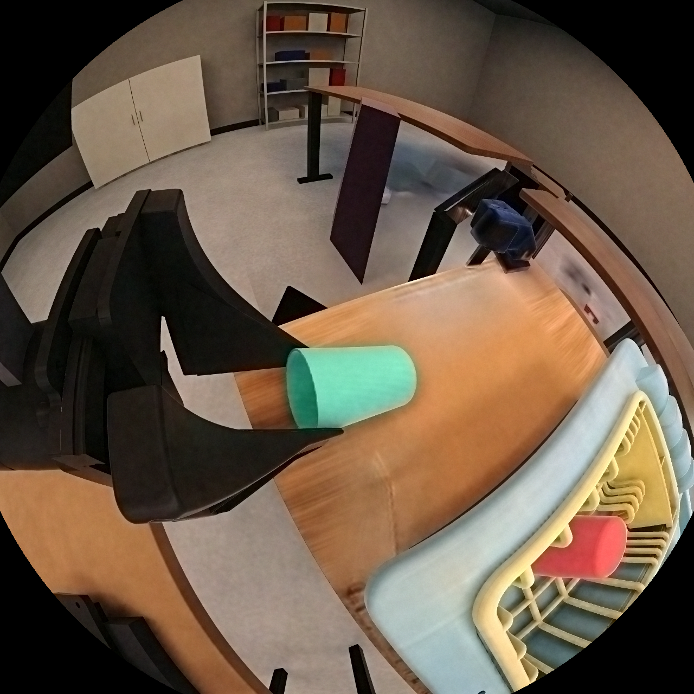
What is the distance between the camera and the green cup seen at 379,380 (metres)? 0.138
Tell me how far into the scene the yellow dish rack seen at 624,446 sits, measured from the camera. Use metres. 0.080
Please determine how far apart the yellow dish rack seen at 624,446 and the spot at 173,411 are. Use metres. 0.194
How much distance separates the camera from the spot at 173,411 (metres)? 0.038
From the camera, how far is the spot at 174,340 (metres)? 0.105
